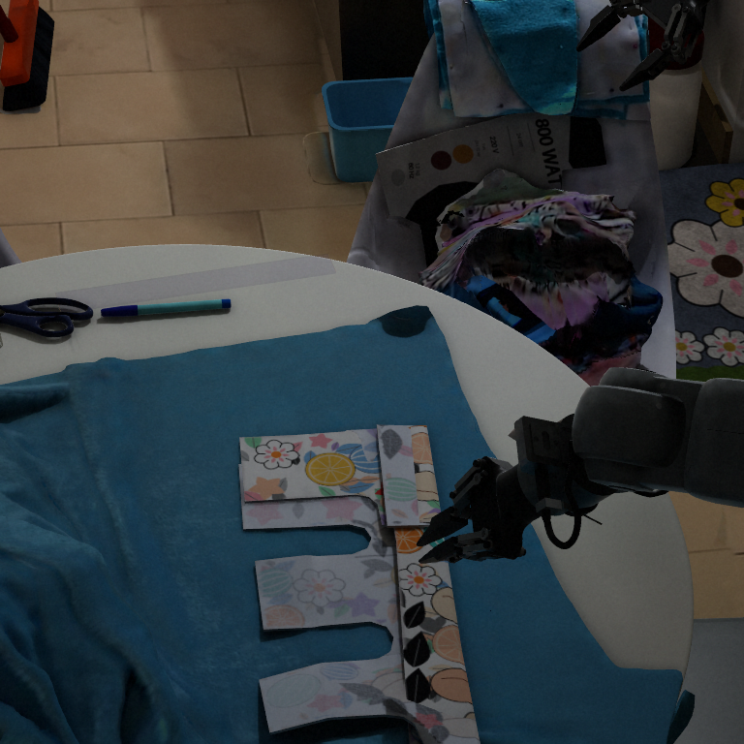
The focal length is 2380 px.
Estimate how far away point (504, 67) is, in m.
3.056
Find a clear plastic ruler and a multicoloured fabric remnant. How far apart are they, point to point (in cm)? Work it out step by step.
Clear plastic ruler: at (306, 266), depth ≈ 265.7 cm
Multicoloured fabric remnant: at (555, 266), depth ≈ 298.8 cm
Gap across the image ≈ 30.3 cm
Depth gap = 298.8 - 265.7 = 33.1 cm
Straight-line distance = sqrt(gap across the image^2 + depth gap^2) = sqrt(30.3^2 + 33.1^2) = 44.9 cm
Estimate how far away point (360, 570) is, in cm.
228.0
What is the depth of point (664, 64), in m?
2.591
